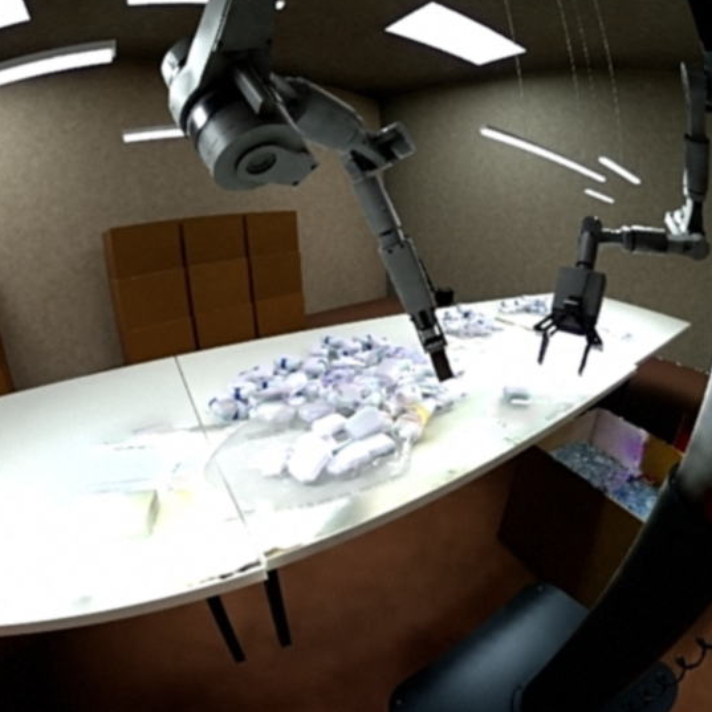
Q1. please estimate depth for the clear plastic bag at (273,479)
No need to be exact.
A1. 17 in.

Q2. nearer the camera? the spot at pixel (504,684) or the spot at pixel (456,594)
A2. The spot at pixel (504,684).

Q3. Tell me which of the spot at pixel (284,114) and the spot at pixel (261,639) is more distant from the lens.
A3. The spot at pixel (261,639).

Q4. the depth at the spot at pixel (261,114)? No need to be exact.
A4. 7 in.

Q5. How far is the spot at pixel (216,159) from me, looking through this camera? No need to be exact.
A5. 7 in.

